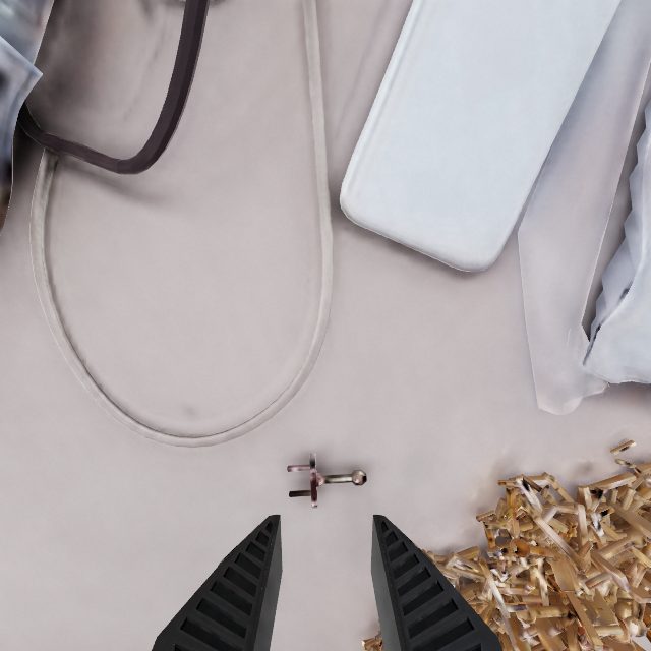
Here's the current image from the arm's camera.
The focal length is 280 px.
Q: What distance is the dark cable at 180,92 from the camera at? Report lengths in mm.
A: About 90 mm
Q: What is the distance between the white phone at 458,152 and the dark cable at 180,92, measured point to point? Report lengths in mm.
A: About 100 mm
Q: Estimate how far from the lens the white phone at 458,152 is. Report lengths in mm.
A: About 109 mm
Q: The metal clasp at 358,480 is less than 300 mm from camera, true? Return a boolean.
A: True
